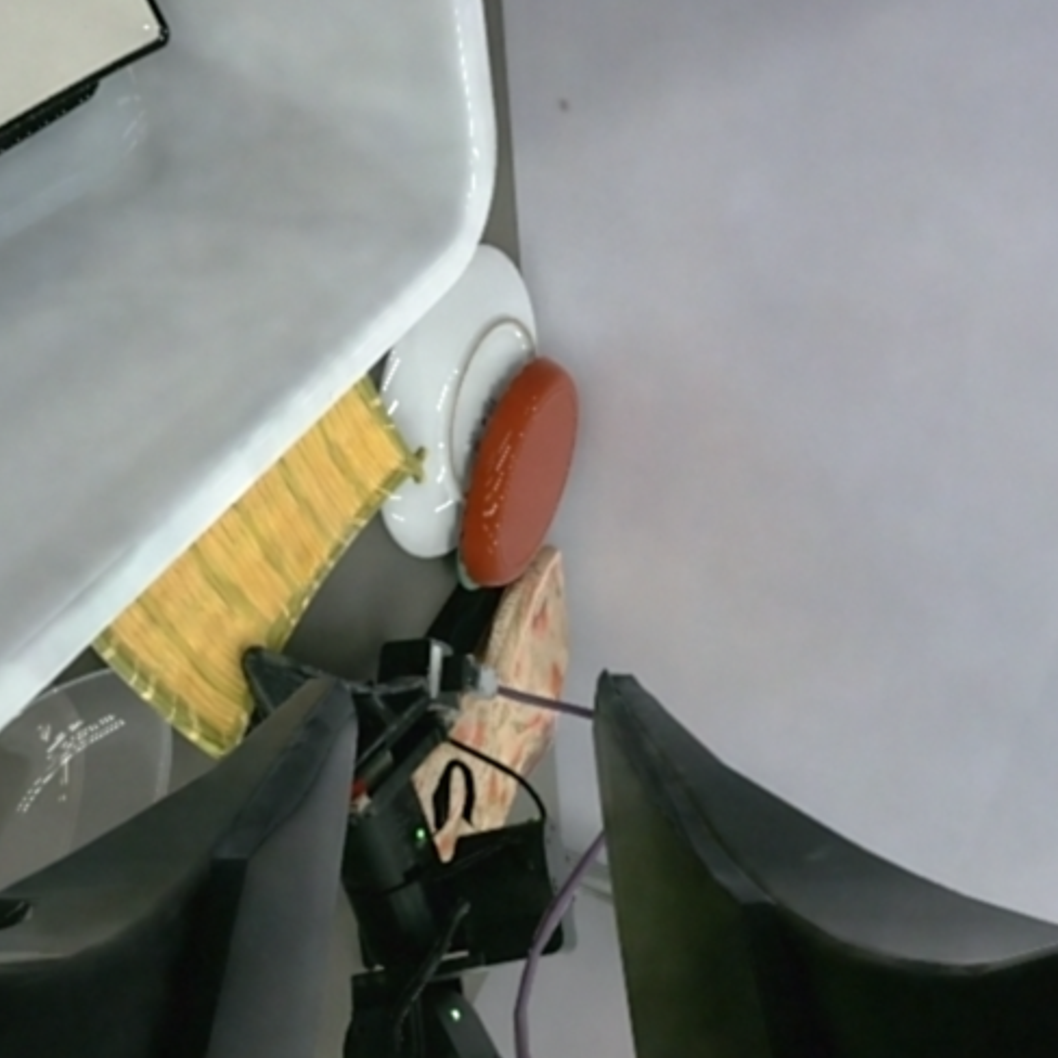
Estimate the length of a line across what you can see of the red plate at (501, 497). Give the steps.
Actual size: about 16.3 cm
Opposite edges: (486, 585), (554, 361)
Size in the image = sqrt((554 - 486)^2 + (585 - 361)^2) = 234 px
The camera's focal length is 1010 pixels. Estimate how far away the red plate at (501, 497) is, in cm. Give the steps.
Distance from the camera = focal length * actual size / size in the image = 1010 * 16.3 / 234 = 70.4 cm
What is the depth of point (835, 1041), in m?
0.061
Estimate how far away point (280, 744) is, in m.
0.112
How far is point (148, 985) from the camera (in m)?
0.067
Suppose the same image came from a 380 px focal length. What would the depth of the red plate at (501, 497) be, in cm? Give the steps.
Distance from the camera = focal length * actual size / size in the image = 380 * 16.3 / 234 = 26.5 cm
